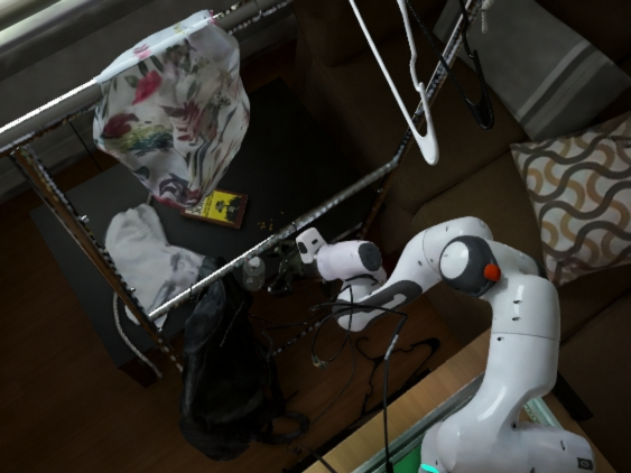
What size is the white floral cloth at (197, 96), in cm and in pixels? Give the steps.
True size ≈ 17.6 cm
Endpoints: (122, 163), (239, 60)
Size in pixels = sqrt((239 - 122)^2 + (163 - 60)^2) = 156 px
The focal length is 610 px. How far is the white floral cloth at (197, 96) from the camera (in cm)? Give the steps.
Distance from the camera = focal length * true size / size in pixels = 610 * 17.6 / 156 = 68.8 cm
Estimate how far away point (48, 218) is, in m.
1.814
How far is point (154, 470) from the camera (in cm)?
204.0
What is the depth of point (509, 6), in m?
1.858
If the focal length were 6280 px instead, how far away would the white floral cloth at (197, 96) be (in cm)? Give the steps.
Distance from the camera = focal length * true size / size in pixels = 6280 * 17.6 / 156 = 708.5 cm
